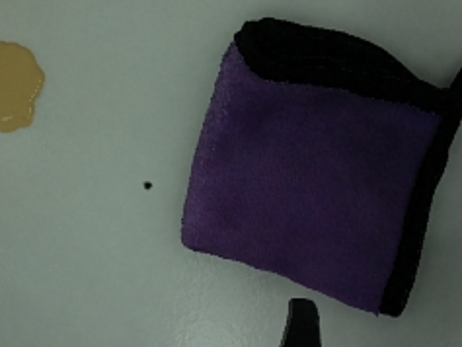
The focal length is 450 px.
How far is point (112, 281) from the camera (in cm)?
22.5
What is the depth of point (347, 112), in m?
0.198
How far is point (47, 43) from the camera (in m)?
0.215
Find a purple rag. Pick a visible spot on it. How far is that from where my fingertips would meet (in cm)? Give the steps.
Where the fingertips would meet: at (436, 323), depth ~ 11.3 cm
Purple rag: at (295, 153), depth ~ 19.7 cm
Forward = object depth - fingertip depth = 19.7 - 11.3 = 8.4 cm
Right of the fingertips ~ -2.5 cm
Down from the fingertips ~ -4.9 cm
Distance = sqrt(forward**2 + right**2 + down**2) = sqrt(8.4**2 + (-2.5)**2 + (-4.9)**2) = 10.0 cm
